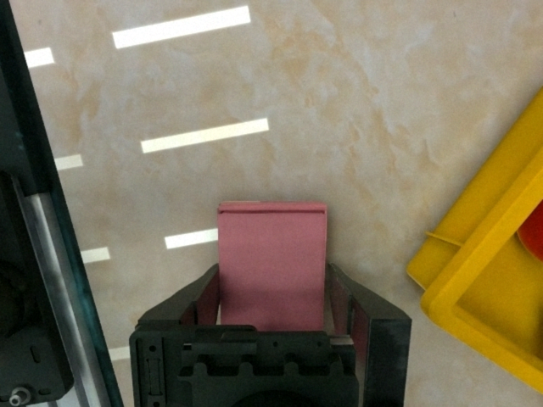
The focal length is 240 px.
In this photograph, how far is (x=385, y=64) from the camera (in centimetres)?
19.1

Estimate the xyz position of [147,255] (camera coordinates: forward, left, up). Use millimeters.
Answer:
(213, 109, -46)

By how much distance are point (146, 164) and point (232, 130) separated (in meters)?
0.078

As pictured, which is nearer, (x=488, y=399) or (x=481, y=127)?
(x=481, y=127)

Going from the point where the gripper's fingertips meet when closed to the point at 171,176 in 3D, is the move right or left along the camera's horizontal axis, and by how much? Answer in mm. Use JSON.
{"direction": "left", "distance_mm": 86}

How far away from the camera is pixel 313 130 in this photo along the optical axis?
0.198 metres

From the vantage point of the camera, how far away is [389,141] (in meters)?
0.199

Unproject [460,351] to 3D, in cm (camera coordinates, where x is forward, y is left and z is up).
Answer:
(22.2, -17.2, -13.5)

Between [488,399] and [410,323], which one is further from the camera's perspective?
[488,399]

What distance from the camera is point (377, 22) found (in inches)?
7.37

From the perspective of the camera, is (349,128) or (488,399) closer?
(349,128)

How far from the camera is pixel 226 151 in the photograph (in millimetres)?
201

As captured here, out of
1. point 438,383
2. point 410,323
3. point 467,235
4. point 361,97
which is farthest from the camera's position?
point 438,383

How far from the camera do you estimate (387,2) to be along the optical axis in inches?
7.30

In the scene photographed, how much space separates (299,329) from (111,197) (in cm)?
18.9

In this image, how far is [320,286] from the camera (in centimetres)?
18.9

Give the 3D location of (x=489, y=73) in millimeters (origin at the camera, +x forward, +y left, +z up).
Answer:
(191, -171, 102)

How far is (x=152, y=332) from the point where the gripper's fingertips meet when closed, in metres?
0.106

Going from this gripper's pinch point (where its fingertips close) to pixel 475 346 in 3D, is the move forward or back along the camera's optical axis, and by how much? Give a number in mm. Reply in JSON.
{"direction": "back", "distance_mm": 50}

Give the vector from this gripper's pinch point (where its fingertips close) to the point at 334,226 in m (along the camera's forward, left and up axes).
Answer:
(0.005, -0.052, 0.044)

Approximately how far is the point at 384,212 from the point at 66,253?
285 mm

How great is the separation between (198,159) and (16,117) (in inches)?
5.91

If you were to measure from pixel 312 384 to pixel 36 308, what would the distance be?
0.751 ft

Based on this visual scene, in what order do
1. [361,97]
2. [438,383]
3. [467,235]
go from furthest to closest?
[438,383], [361,97], [467,235]

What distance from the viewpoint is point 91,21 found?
18.9 centimetres

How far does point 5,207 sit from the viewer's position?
0.189 meters

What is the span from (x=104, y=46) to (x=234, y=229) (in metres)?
0.176
